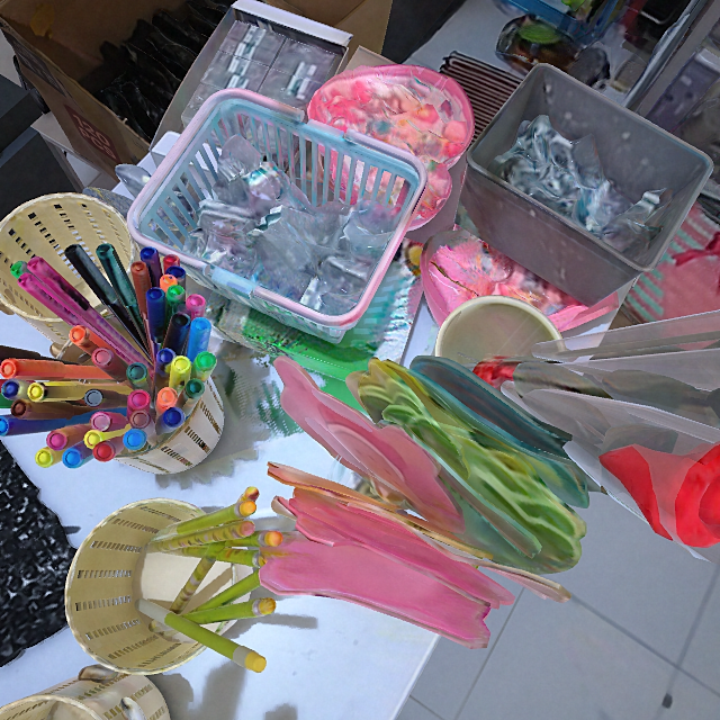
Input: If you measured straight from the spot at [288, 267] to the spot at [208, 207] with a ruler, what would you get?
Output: 6.5 centimetres
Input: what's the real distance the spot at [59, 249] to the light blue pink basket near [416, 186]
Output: 24.7 centimetres
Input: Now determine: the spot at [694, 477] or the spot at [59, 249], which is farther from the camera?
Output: The spot at [59, 249]
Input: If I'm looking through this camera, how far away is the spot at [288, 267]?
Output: 40.3 centimetres
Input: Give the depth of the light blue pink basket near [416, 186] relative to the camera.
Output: 38.2 centimetres
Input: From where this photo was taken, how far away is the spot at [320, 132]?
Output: 38.8 centimetres
